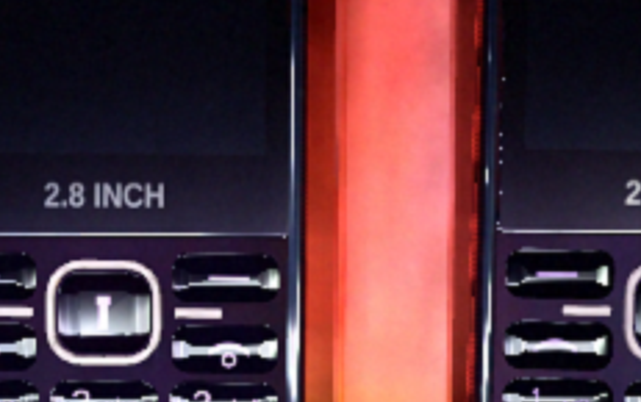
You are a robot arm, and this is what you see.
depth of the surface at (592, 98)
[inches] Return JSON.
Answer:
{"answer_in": 5.8}
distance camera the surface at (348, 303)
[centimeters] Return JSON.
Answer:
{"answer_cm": 14.6}
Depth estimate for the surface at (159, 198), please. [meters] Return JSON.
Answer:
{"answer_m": 0.146}
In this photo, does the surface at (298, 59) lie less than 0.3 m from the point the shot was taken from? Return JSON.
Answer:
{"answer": true}
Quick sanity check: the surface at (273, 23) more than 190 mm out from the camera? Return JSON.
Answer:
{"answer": false}
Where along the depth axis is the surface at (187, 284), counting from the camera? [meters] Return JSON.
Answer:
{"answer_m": 0.145}
